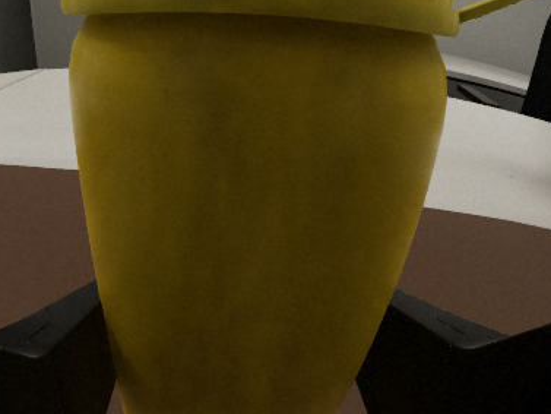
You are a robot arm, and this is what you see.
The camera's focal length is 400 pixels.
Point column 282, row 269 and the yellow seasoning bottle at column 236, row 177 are 1.4 centimeters apart.
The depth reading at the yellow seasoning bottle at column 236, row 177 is 4.4 centimeters.
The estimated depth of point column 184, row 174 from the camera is 4.4 centimeters.
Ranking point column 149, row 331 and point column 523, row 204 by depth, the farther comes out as point column 523, row 204.
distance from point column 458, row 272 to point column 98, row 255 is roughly 33.0 centimeters
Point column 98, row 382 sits 7.2 centimeters from the camera.
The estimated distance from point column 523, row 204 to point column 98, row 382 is 55.0 centimeters.
